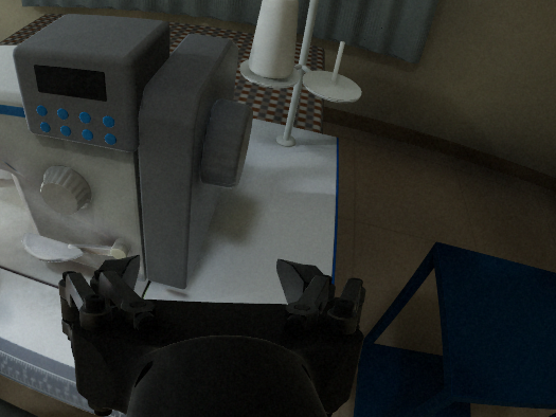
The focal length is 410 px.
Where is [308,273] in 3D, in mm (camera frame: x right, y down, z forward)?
(15, 30, 190)

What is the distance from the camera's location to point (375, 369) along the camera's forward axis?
1.116 meters

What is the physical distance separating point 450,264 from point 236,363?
838mm

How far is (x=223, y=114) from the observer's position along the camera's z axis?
31.9 centimetres

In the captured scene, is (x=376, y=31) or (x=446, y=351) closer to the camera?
(x=446, y=351)

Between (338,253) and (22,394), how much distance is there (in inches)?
47.64

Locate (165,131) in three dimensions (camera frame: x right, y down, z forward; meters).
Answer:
(-0.081, -0.056, 0.283)

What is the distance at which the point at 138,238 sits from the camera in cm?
37.8

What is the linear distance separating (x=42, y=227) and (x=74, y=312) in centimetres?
30.3

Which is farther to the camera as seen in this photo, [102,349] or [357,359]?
[357,359]

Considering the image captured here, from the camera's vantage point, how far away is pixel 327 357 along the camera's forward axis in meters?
0.113

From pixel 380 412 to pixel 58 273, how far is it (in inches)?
37.77

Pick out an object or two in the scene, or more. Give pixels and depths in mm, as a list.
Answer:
- thread stand (322, 83): 527 mm
- white thread cone (282, 38): 466 mm
- handwheel (233, 147): 317 mm
- sewing machine (49, 87): 253 mm

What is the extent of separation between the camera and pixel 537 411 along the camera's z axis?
47.53 inches

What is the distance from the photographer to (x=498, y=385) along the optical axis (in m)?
0.630

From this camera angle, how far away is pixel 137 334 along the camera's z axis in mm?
109

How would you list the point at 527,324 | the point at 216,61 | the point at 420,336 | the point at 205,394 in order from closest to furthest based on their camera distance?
the point at 205,394 → the point at 216,61 → the point at 527,324 → the point at 420,336

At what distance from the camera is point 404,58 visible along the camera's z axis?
73.07 inches
